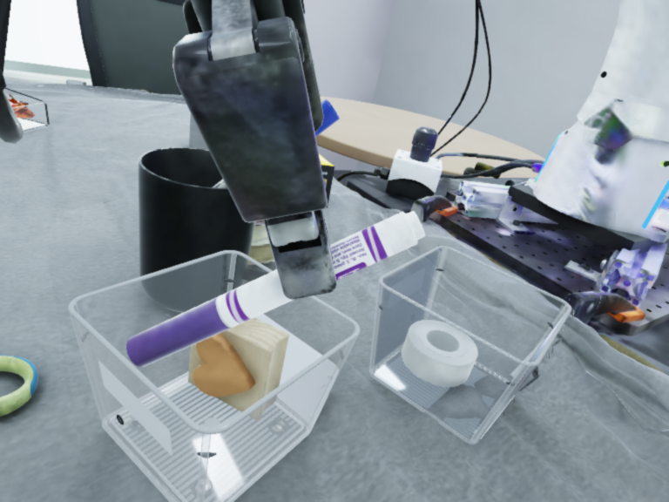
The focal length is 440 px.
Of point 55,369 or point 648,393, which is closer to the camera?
point 55,369

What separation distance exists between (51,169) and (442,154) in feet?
2.093

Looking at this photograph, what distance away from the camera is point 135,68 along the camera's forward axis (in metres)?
1.522

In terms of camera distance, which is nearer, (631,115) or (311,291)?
(311,291)

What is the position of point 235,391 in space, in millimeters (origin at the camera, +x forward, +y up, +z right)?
(240, -76, -53)

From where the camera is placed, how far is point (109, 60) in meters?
1.457

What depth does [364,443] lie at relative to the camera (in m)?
0.254

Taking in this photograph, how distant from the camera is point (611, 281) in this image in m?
0.489

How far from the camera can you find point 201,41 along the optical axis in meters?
0.095

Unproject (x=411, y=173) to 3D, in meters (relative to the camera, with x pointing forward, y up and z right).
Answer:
(0.665, 0.116, 0.116)

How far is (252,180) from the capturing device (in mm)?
122

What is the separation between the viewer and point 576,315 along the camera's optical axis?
0.399 m

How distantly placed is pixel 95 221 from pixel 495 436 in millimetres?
386

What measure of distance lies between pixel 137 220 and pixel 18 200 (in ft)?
0.377

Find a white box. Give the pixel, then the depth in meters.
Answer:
(408, 173), 0.666 meters

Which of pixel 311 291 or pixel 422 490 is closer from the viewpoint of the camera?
pixel 311 291

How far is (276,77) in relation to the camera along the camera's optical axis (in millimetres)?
95

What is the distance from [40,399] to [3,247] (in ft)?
0.581
